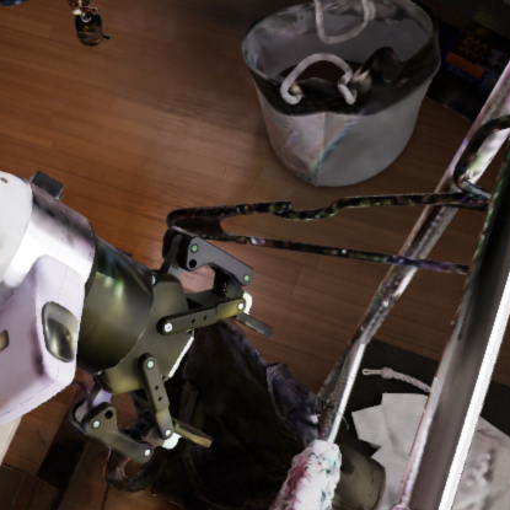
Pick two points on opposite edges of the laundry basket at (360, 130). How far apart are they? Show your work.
True span ~ 38.3 cm
Edge pixels: (258, 93), (424, 93)
Apparent span = 424 - 258 = 166 px
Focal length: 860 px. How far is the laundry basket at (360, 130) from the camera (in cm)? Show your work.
Depth = focal length * true span / apparent span = 860 * 38.3 / 166 = 198.4 cm
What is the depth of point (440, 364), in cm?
41.2
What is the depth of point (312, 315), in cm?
209.8
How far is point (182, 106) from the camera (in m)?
2.312
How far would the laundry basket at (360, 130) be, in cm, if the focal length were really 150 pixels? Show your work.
Depth = focal length * true span / apparent span = 150 * 38.3 / 166 = 34.6 cm
